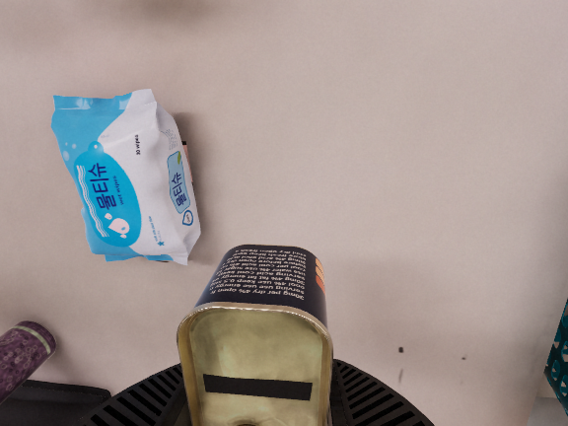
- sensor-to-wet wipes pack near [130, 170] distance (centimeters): 21.5
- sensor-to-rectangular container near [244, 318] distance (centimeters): 10.8
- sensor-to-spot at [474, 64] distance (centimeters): 20.7
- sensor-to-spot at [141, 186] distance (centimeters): 22.1
